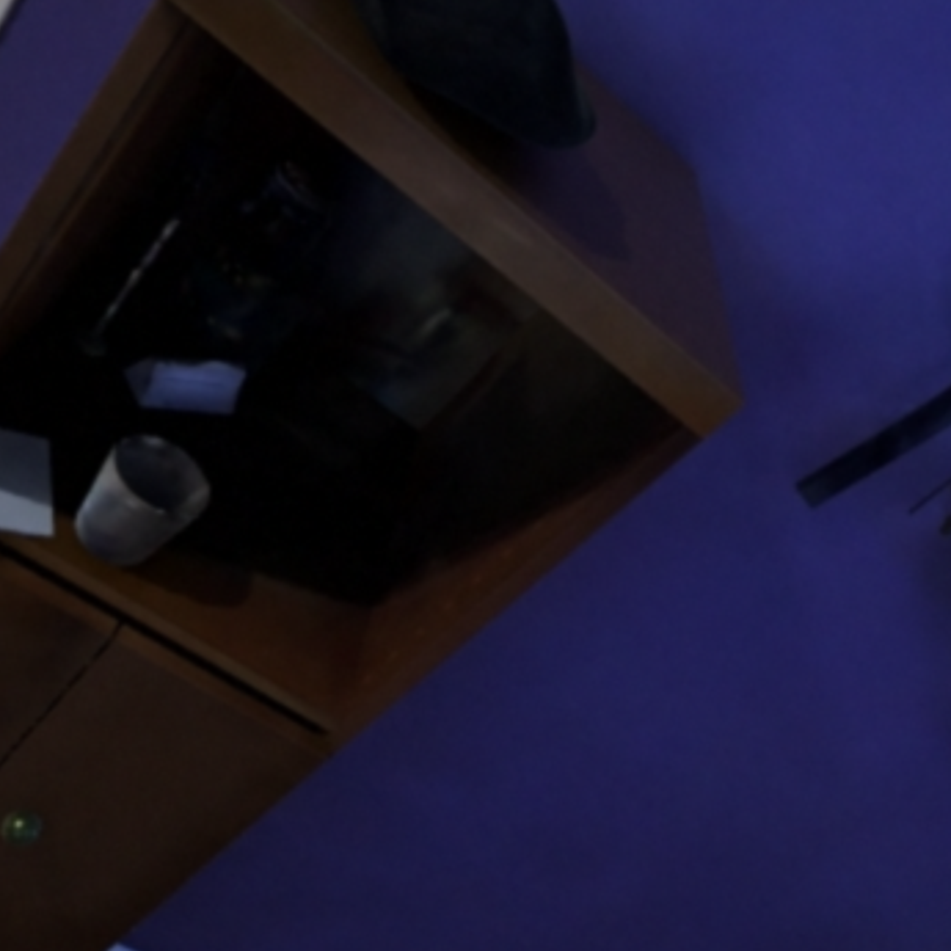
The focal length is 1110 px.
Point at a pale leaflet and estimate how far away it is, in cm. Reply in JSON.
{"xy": [15, 497], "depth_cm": 70.8}
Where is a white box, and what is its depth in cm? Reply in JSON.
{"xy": [158, 387], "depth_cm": 85.3}
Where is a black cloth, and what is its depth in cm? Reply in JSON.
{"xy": [425, 4], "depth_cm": 52.2}
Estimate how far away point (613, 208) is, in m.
0.695
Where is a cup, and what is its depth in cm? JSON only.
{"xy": [169, 497], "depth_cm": 75.6}
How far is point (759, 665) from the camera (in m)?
1.315
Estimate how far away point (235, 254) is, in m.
0.884
